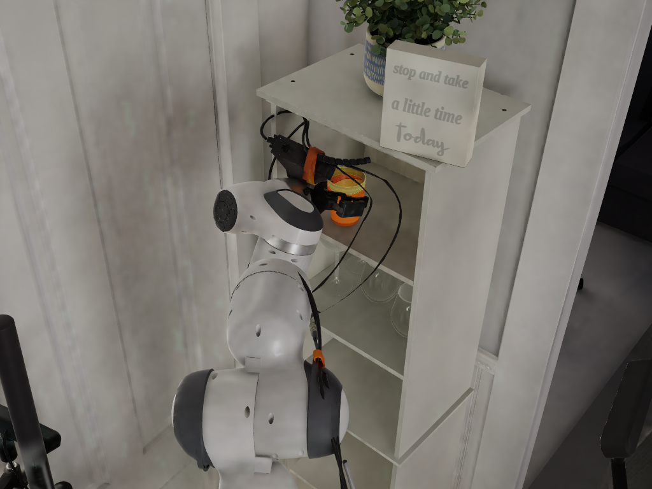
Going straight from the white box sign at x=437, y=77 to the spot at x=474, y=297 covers 2 ft.
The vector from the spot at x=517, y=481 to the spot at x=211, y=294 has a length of 3 ft.
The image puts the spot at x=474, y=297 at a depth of 6 ft.
